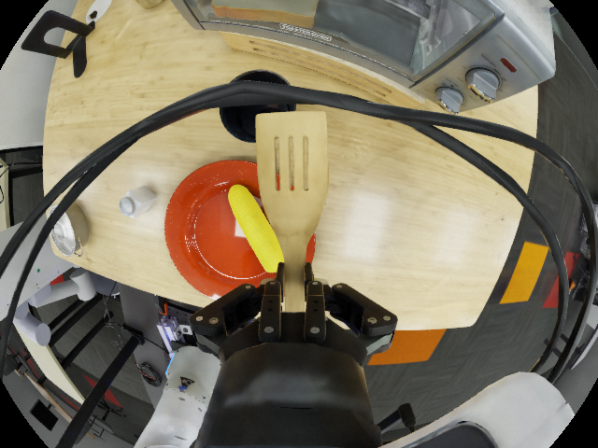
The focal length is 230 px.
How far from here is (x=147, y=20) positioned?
0.251 meters

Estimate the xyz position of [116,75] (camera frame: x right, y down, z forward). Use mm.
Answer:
(-355, -290, 283)

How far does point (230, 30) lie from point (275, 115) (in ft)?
0.595

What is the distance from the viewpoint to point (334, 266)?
0.400 meters

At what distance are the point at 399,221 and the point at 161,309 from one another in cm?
59.4

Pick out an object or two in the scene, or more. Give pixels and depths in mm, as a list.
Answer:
- wooden slotted spatula (297, 208): 195 mm
- salt shaker (135, 207): 304 mm
- wooden slotted stand (308, 59): 264 mm
- silver pot (77, 220): 334 mm

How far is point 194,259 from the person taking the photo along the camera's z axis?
0.381 meters

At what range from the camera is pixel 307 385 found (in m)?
0.064

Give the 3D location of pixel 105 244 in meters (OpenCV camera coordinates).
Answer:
(-0.430, 0.045, 0.387)

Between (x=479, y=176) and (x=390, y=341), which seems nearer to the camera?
(x=390, y=341)

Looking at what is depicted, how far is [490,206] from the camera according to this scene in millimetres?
368

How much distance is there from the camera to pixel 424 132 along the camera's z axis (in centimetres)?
6.1

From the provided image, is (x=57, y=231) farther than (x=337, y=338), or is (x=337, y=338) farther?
(x=57, y=231)

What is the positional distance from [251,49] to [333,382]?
0.392 metres

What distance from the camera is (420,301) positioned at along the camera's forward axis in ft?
1.407

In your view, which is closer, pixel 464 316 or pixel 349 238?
pixel 349 238

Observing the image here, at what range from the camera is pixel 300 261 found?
0.675ft

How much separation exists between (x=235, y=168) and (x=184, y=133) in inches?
4.54
